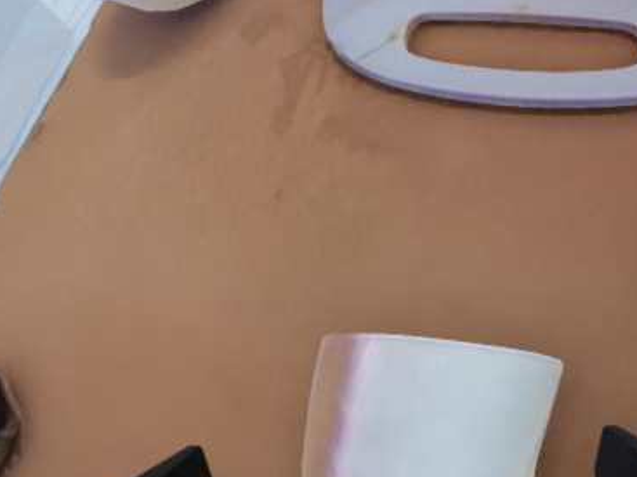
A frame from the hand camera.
What's the spatial distance between the spot at (592, 346) and the spot at (608, 127) (millimeters)? Just the number.
82
Is the spot at (26, 354) in excess of 100 millimeters from the lens?
yep
In terms of distance from the camera, does the spot at (426, 42) exceed the spot at (601, 313)?
yep
the depth at the spot at (452, 82) (millimeters)? Just the number.
204
the spot at (592, 346) further than 300 millimeters from cam
nope
The spot at (608, 127) nearer to the lens than the spot at (118, 333)?
yep
Say how far the spot at (426, 42) is from the spot at (118, 333). Answer in millimeters. Just the number.
183
